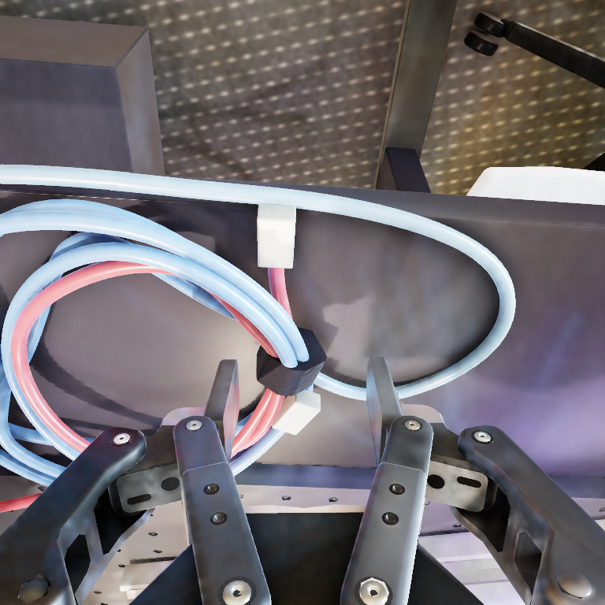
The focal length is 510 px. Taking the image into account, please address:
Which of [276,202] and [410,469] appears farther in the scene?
[276,202]

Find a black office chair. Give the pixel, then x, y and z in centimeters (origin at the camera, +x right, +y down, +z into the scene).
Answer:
[537, 43], at (31.7, -34.9, 68.8)

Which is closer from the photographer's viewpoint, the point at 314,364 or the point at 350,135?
the point at 314,364

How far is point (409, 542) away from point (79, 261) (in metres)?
0.123

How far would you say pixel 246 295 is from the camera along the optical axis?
0.164m

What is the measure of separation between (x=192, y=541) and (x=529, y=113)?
0.903 metres

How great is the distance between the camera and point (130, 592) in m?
0.325

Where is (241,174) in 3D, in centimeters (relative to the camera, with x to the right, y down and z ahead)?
(-10.9, -22.8, 90.7)

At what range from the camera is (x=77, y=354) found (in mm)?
215

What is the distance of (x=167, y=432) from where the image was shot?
0.150 meters

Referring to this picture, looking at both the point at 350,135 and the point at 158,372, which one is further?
the point at 350,135

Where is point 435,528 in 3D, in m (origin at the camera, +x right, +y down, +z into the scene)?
(0.078, 0.134, 0.300)

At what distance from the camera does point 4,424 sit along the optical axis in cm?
22.6

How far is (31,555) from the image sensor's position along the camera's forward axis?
0.343 feet

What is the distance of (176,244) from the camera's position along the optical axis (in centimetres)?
15.1

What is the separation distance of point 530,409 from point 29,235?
225 millimetres

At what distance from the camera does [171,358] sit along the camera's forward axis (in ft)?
0.711

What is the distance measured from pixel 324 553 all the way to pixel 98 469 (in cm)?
6.0
